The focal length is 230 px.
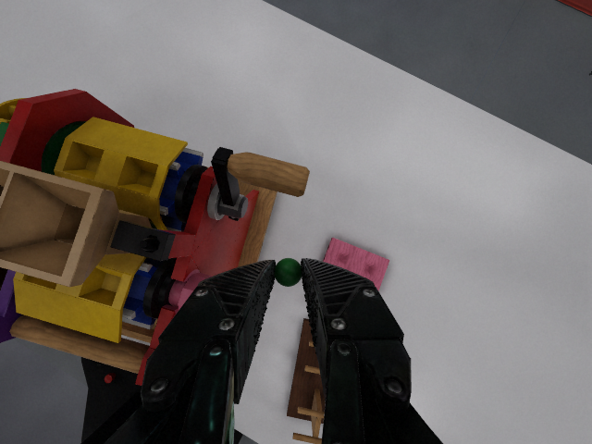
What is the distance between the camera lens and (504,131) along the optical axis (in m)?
0.36

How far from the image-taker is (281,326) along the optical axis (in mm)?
341

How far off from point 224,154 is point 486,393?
461 millimetres

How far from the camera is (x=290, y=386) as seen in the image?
333mm

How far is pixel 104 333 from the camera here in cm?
15.8

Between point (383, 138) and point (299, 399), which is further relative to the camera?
point (383, 138)

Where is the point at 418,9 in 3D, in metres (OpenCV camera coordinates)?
(0.660, -1.144, 1.257)

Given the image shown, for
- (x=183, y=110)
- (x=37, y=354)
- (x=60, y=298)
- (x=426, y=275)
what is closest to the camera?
(x=60, y=298)

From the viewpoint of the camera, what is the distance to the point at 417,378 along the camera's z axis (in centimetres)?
33.2

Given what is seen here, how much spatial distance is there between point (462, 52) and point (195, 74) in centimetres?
149.4

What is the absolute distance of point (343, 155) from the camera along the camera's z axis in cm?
36.2

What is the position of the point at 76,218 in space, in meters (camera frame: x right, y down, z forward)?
(-0.126, -0.002, 0.134)

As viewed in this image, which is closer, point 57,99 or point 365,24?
point 57,99

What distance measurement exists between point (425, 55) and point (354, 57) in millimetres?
1203

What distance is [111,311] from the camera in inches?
6.02

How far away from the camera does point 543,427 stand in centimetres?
32.4

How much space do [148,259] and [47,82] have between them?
1.423 ft
